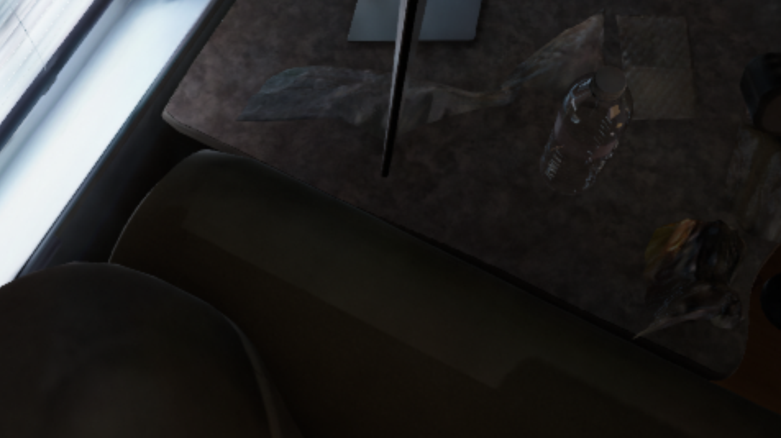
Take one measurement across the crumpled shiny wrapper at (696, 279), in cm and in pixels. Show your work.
Real span: about 9.2 cm
Endpoints: (645, 277), (736, 281)
Span in the image = sqrt((736 - 645)^2 + (281 - 277)^2) = 91 px
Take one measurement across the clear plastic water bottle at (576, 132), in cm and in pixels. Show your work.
Real span: about 6.1 cm
Endpoints: (554, 122), (614, 149)
Span in the image = sqrt((614 - 554)^2 + (149 - 122)^2) = 66 px
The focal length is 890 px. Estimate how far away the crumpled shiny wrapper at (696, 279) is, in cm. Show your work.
Distance from the camera = focal length * real span / span in the image = 890 * 9.2 / 91 = 90.0 cm
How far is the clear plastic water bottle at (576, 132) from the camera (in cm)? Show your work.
Distance from the camera = focal length * real span / span in the image = 890 * 6.1 / 66 = 82.3 cm
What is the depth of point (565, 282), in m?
0.90
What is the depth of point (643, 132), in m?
0.97
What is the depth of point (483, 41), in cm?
101.5
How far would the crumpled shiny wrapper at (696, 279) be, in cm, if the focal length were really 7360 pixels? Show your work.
Distance from the camera = focal length * real span / span in the image = 7360 * 9.2 / 91 = 744.1 cm
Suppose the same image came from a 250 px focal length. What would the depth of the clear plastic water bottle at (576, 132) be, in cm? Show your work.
Distance from the camera = focal length * real span / span in the image = 250 * 6.1 / 66 = 23.1 cm
